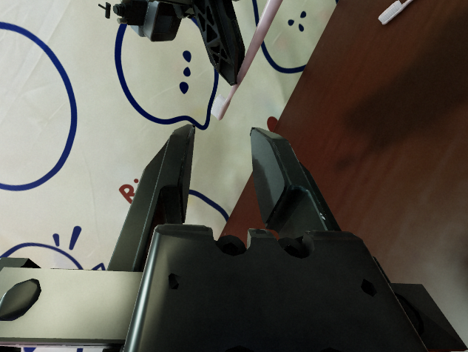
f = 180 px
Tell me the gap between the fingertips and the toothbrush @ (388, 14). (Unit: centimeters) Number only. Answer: 38.6
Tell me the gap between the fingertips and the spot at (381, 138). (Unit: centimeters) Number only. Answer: 23.4
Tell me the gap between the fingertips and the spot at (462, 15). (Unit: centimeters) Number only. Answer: 32.8
